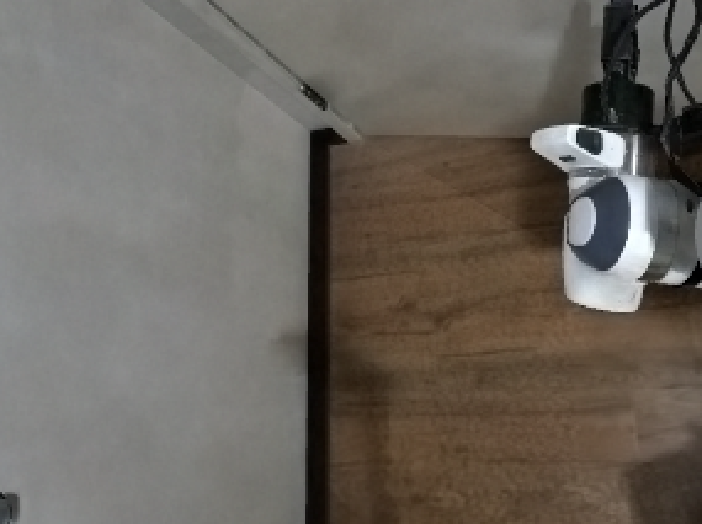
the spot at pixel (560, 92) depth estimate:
4.6ft
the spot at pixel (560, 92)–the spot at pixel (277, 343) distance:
2.7ft
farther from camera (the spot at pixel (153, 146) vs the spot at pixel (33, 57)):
the spot at pixel (153, 146)
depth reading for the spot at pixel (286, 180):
5.7ft
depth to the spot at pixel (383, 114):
5.7ft
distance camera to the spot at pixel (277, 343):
5.4ft
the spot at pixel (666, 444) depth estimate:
4.9ft
